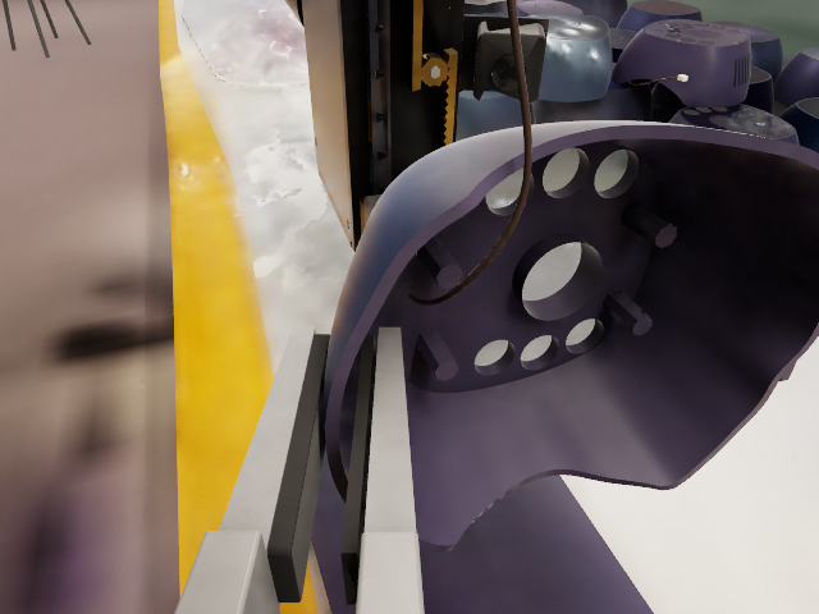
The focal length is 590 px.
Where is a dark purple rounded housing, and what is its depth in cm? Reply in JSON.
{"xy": [678, 58], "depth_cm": 43.4}
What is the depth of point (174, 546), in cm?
98.9
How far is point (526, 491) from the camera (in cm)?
22.9
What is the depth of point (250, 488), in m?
0.08
